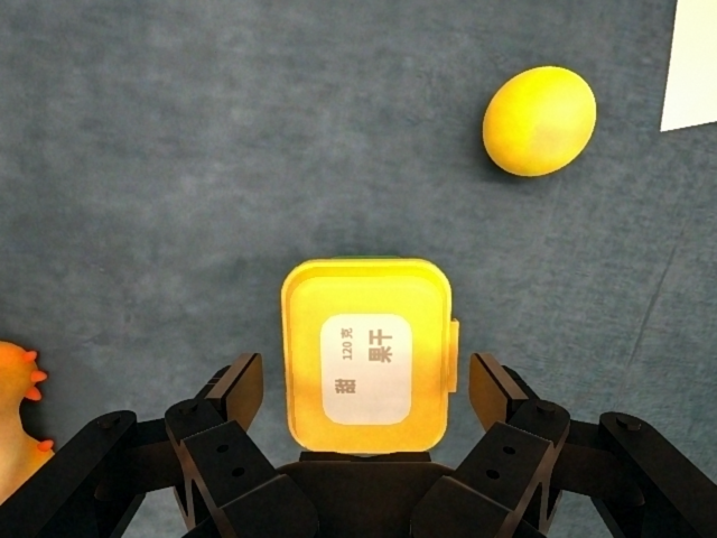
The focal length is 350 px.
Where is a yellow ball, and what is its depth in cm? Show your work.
Location: (524, 110)
Opposite edges: (503, 85), (574, 156)
Size in pixels = √((574 − 503)² + (156 − 85)²) = 100 px
Actual size ≈ 4.7 cm
Depth = focal length × actual size ÷ size in pixels = 350 × 4.7 ÷ 100 = 16.4 cm
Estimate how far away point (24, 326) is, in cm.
22.9
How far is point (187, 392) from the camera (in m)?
0.235
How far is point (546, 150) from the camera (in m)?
0.159
